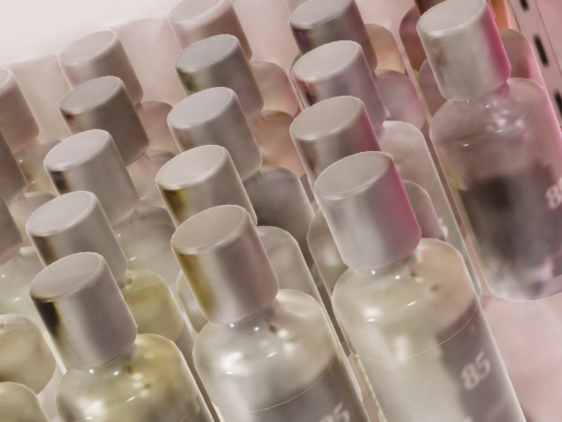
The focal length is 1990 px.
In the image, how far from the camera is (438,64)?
0.651 m

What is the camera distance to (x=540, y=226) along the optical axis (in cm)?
66.5

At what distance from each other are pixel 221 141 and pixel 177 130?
0.015 m

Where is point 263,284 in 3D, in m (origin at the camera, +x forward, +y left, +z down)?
(0.582, 0.005, 0.021)

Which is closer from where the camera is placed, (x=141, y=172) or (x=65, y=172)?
(x=65, y=172)

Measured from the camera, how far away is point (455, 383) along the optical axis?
0.588m

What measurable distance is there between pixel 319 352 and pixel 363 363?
0.015 m

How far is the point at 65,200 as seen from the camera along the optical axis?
0.637 m

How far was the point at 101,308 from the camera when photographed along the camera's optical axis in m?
0.584

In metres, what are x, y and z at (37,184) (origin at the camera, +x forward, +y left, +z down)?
(0.756, 0.093, -0.010)

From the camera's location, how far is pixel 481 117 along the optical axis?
65.6 cm

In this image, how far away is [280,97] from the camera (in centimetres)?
75.1

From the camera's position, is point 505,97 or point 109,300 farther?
point 505,97

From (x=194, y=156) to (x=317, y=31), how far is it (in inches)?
3.35

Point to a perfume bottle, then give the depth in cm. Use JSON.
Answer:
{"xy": [110, 389], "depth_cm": 59.3}

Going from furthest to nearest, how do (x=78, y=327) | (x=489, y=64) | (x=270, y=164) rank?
(x=270, y=164) → (x=489, y=64) → (x=78, y=327)

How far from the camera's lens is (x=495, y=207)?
26.09 inches

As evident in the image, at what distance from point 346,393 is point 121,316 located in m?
0.072
